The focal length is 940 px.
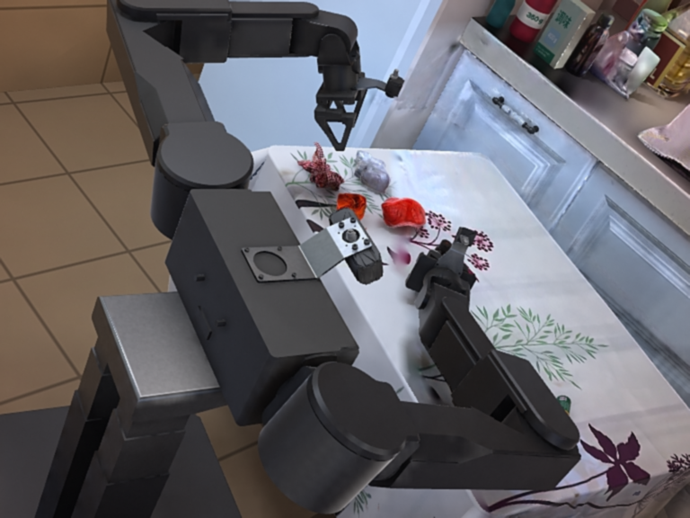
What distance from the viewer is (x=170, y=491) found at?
155.0 centimetres

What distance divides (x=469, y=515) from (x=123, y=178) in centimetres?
151.6

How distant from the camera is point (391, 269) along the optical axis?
162.0 cm

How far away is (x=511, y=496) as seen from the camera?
1.337 m

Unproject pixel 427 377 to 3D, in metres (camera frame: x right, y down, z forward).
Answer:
(0.127, 0.183, 1.453)

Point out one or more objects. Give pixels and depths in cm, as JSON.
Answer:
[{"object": "red bottle", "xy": [535, 15], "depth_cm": 205.4}, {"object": "crumpled grey plastic bag", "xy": [369, 165], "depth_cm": 176.3}, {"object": "brown sauce bottle", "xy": [585, 56], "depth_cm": 203.2}]

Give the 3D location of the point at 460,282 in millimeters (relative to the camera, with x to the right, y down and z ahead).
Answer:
(184, 38, 1501)

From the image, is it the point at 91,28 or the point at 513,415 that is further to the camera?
the point at 91,28

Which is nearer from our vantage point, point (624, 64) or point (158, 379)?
point (158, 379)

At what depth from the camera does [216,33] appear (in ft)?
4.687

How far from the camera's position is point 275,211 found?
3.726 ft

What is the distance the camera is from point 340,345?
100.7 centimetres

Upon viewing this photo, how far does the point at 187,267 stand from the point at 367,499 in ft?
1.913

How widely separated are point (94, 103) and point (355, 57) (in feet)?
4.487

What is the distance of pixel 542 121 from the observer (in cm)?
204.2

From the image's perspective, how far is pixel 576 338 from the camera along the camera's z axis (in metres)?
1.680

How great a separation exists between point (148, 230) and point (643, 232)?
3.916 feet
